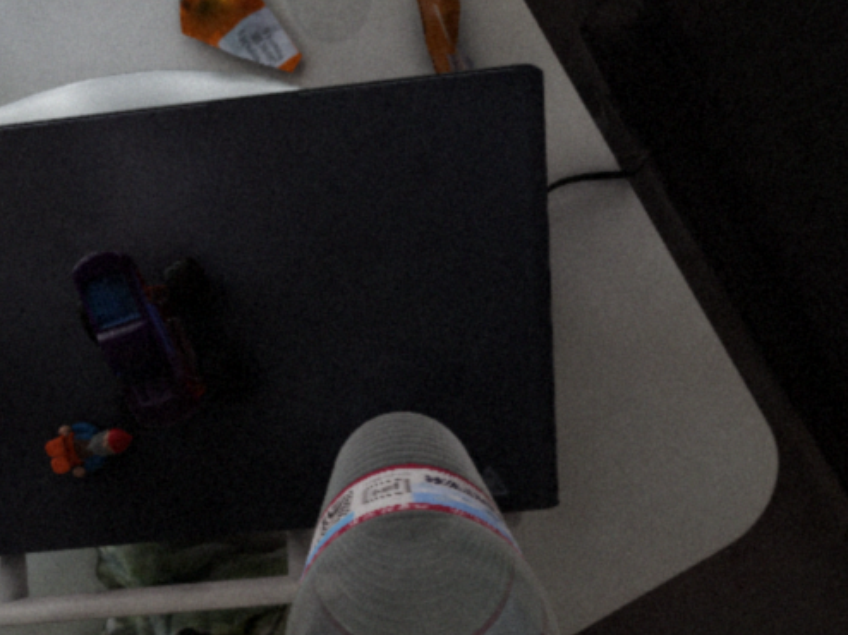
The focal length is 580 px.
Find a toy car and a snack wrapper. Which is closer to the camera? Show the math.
Toy car: pixel (133, 313), depth ≈ 22.2 cm
Snack wrapper: pixel (229, 4), depth ≈ 40.9 cm
Comparison: 22.2 < 40.9
Answer: toy car
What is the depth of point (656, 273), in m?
0.459
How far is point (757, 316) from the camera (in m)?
1.080
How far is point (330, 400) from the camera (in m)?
0.274
